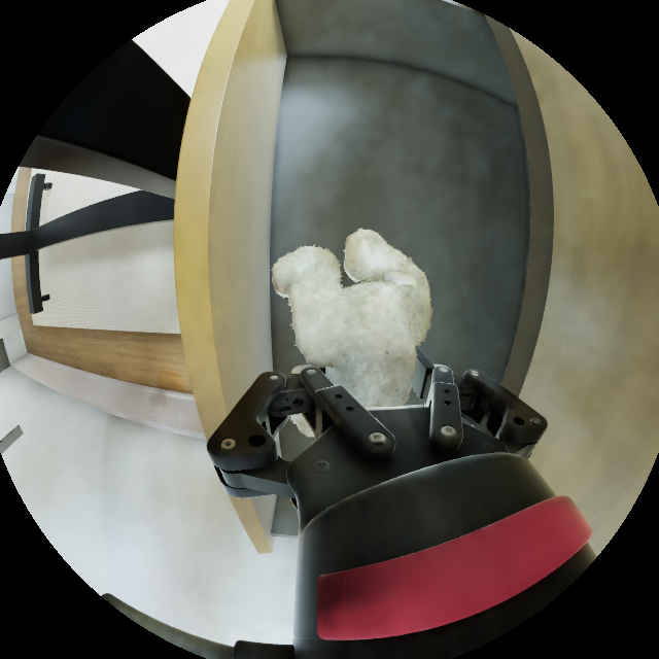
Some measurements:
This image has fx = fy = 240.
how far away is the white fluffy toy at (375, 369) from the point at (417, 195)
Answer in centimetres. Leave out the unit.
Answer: 27.6
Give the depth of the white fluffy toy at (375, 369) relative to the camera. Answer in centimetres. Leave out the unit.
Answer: 11.0
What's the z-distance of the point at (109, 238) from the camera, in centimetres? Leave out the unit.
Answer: 53.2
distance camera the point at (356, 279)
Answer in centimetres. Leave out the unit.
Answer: 15.6
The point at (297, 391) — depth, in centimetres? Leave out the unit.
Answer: 11.4
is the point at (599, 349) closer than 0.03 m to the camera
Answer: no
